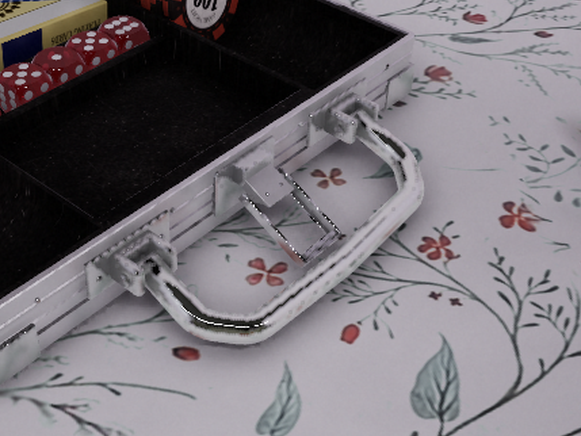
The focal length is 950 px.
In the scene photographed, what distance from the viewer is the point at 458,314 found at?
0.293 meters

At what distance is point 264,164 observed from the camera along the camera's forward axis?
30.7cm

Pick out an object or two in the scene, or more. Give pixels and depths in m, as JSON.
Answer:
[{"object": "red die", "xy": [123, 31], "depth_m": 0.373}, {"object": "red black poker chip", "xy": [210, 10], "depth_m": 0.392}]

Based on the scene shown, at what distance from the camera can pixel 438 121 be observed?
0.371 metres

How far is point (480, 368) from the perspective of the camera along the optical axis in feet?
0.909

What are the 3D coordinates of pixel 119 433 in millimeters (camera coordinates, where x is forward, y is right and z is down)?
(253, -46, 58)

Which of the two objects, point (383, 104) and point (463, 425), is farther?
point (383, 104)

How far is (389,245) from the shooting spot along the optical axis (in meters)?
0.315

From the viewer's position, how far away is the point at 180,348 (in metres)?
0.277

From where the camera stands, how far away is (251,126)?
1.065ft

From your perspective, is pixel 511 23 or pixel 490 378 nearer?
pixel 490 378

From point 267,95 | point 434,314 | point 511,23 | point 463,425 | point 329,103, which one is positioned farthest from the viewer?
point 511,23

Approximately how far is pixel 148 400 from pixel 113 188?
0.086 meters

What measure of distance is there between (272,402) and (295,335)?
0.026 metres

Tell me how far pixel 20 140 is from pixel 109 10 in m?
0.086

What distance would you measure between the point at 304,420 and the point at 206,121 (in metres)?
0.134

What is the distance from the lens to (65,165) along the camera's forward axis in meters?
0.327

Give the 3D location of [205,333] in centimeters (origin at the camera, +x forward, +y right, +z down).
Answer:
(26.9, -2.4, 3.3)
